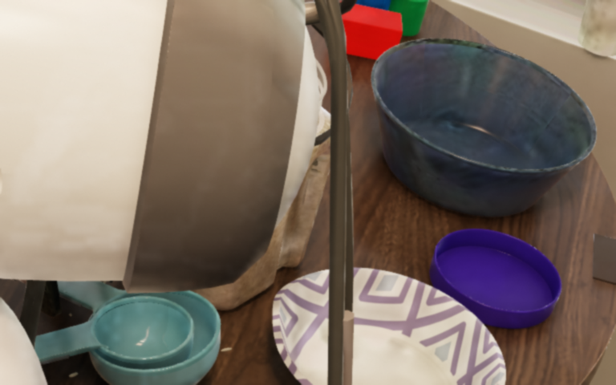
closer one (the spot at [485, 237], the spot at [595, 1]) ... spot at [485, 237]
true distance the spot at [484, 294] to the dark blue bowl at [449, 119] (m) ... 0.21
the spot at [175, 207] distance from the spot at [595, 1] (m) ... 1.59
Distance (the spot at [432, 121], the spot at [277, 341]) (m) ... 0.37
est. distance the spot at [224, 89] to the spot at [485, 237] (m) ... 0.84
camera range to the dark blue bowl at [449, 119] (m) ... 1.42
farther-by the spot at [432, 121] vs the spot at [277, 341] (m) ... 0.31
